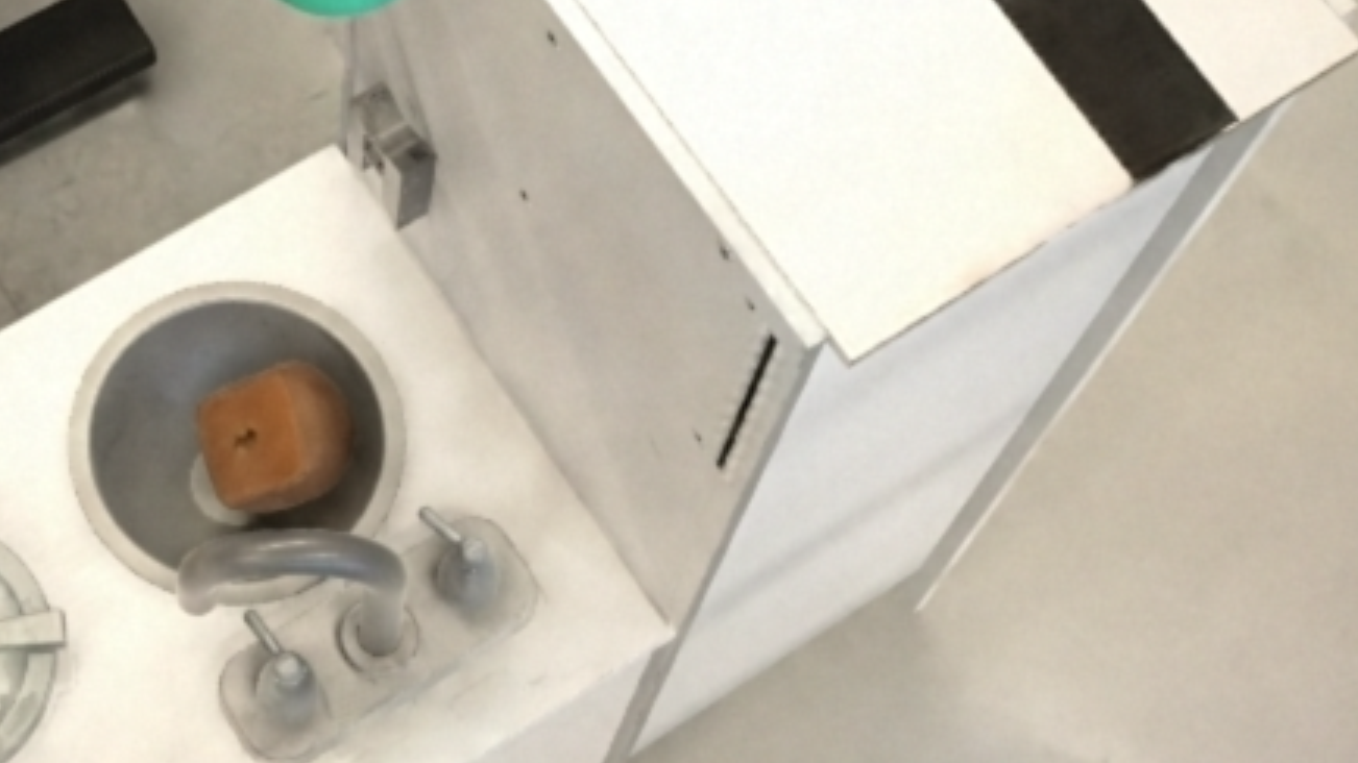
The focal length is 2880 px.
> What is the distance between the camera and the brown plush toy seen at (248, 454)? Reply in plain English.
Roughly 5 feet from the viewpoint.
